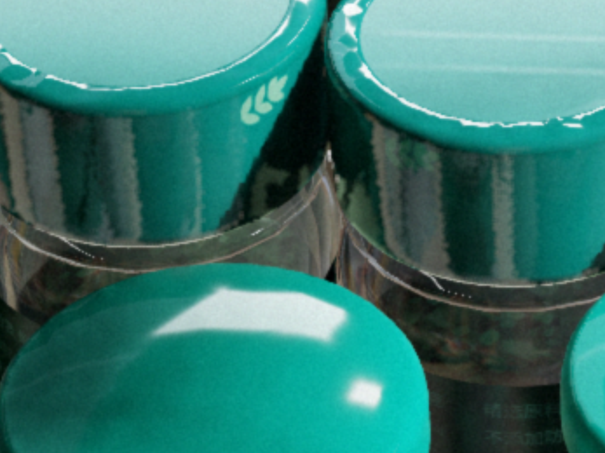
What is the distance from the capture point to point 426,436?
0.40 metres

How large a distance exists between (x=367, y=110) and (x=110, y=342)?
5.0cm

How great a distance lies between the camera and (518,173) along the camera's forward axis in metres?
0.44

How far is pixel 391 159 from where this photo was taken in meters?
0.44

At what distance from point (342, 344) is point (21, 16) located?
0.07m

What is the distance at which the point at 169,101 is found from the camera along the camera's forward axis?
0.45 metres

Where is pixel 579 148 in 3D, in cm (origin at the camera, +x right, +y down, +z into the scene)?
(2.9, -0.8, 43.8)

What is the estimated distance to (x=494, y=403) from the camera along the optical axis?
1.501ft

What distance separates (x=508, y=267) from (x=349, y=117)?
0.076 feet

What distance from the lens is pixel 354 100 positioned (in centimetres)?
44.5

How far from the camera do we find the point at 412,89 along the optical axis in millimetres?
445

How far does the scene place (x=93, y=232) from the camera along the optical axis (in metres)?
0.46

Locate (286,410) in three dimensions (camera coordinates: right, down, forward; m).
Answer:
(-0.001, 0.017, 0.398)

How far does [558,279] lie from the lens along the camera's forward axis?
448 millimetres

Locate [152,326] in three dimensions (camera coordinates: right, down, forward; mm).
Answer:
(-15, 10, 409)
